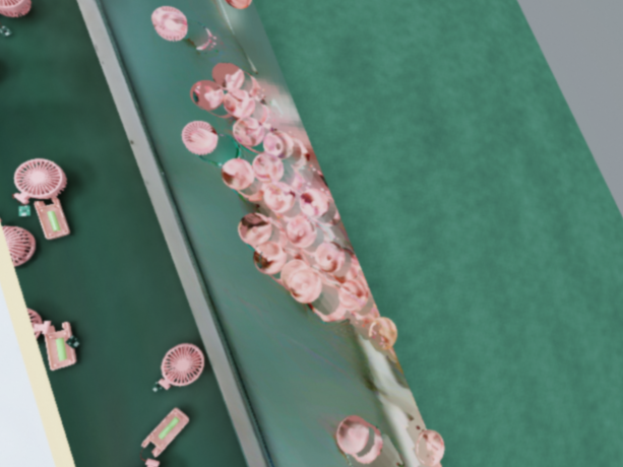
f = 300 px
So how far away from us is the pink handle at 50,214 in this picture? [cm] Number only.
72.3
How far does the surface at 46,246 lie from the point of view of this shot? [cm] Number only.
72.3
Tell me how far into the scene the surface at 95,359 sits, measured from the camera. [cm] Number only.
70.9
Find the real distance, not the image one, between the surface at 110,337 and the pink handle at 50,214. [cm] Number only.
32.3
